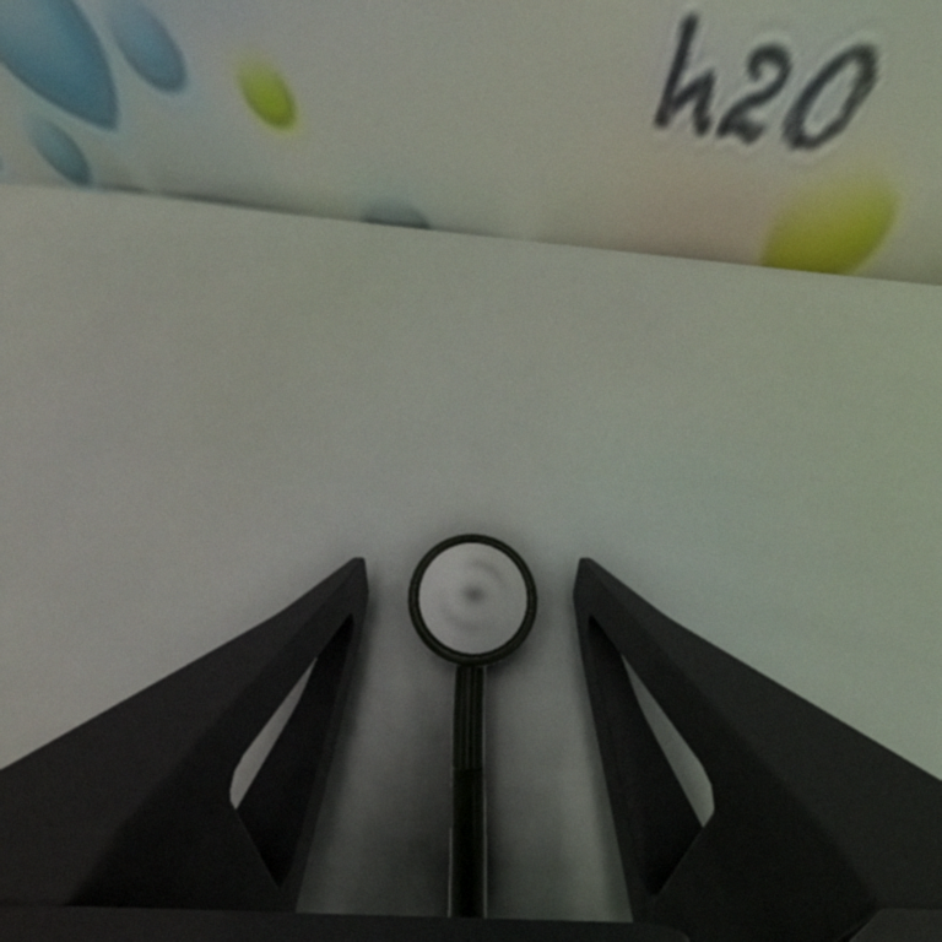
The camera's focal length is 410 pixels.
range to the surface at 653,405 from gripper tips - 4.0 inches
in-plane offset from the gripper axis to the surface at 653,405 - 2.8 inches right; 1.0 inches up
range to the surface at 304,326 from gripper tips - 5.3 inches
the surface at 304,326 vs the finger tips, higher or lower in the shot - higher
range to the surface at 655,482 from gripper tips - 3.0 inches
